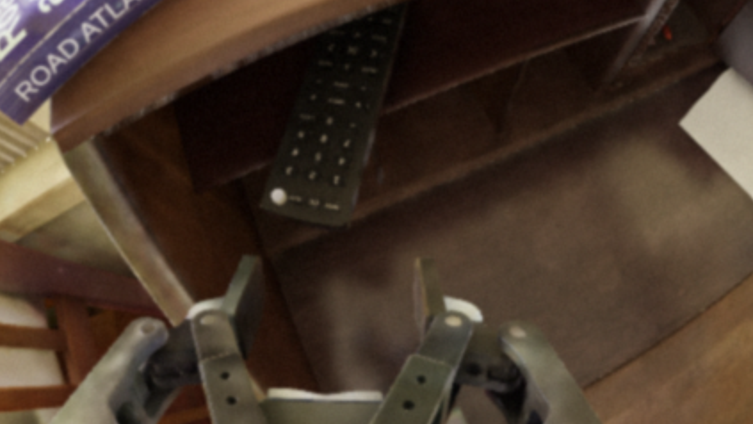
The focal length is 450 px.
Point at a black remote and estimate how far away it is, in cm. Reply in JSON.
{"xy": [324, 111], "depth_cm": 25.3}
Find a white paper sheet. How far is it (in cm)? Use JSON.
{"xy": [748, 130], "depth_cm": 38.2}
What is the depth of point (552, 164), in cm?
39.7
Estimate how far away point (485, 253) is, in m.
0.381
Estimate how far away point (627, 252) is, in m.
0.366
